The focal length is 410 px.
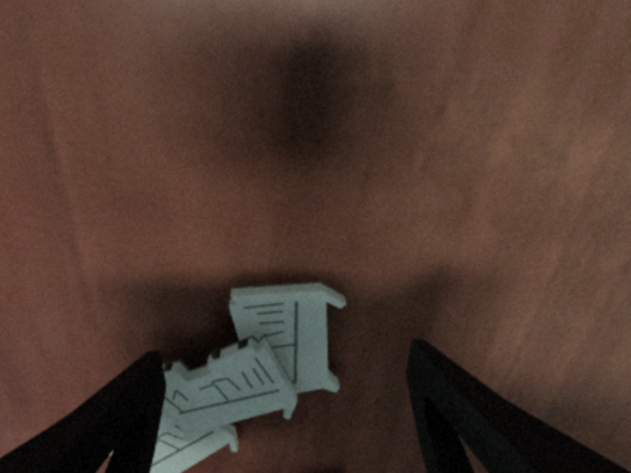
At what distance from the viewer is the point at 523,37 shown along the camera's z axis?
0.103m

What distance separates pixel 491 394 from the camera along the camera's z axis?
0.268 ft

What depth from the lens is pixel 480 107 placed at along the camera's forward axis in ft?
0.362

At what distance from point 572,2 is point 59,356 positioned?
0.610 feet

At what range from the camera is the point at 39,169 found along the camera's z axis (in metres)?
0.109

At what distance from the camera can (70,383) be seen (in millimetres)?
149

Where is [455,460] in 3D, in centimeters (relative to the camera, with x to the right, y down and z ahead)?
(3.2, 5.1, 9.6)

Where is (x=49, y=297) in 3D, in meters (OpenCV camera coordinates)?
(-0.088, 0.020, 0.130)

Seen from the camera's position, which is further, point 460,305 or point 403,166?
point 460,305

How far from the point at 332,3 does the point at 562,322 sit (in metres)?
0.130

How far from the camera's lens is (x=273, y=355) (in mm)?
133

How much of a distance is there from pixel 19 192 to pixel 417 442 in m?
0.176

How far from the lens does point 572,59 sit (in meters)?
0.106

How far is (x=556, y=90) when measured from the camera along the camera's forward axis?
0.361 feet

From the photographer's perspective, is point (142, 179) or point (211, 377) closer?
point (142, 179)

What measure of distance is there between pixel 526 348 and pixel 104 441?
0.141m
